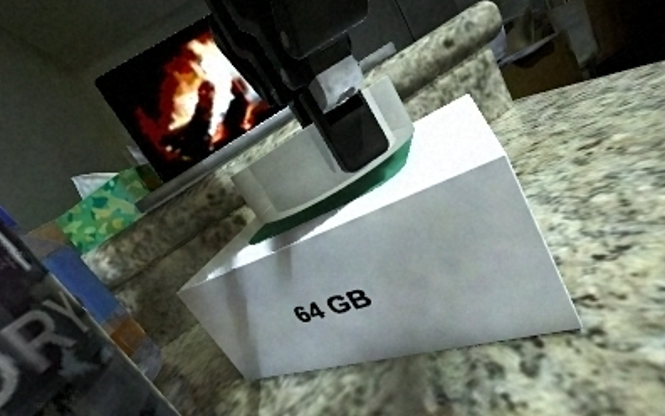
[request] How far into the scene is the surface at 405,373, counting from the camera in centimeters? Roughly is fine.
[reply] 13cm.
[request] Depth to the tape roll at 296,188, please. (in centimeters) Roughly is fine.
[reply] 14cm.
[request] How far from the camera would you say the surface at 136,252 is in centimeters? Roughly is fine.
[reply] 28cm.
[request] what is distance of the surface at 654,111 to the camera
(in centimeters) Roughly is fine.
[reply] 22cm.
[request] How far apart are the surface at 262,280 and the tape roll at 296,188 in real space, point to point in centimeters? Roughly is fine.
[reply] 4cm.
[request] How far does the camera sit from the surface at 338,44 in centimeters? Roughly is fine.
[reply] 11cm.
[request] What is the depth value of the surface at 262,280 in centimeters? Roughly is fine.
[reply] 14cm.
